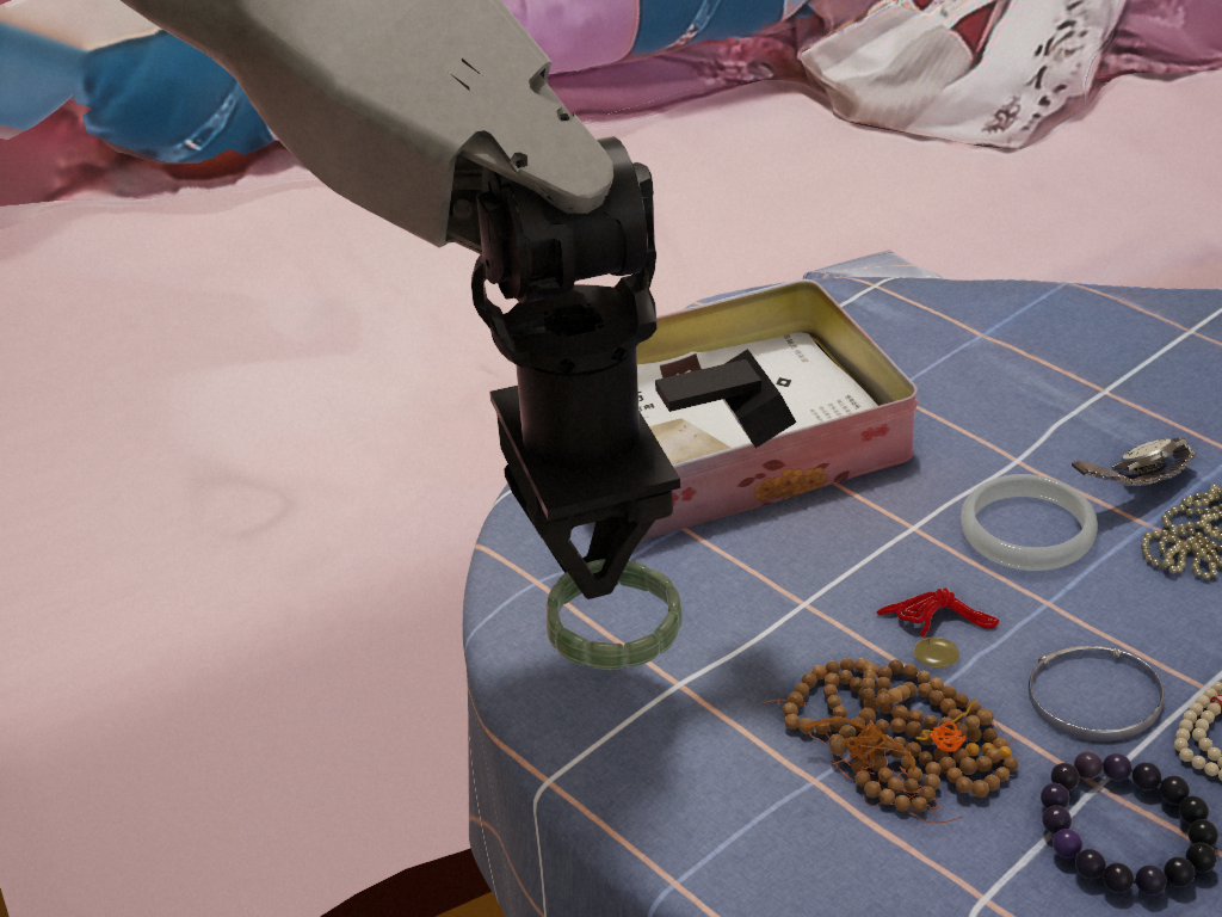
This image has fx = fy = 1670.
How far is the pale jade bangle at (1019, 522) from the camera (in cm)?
91.4
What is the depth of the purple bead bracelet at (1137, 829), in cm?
72.7
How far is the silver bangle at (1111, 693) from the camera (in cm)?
83.5
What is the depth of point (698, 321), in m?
1.09
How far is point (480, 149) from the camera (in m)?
0.70
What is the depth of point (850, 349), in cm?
107.0
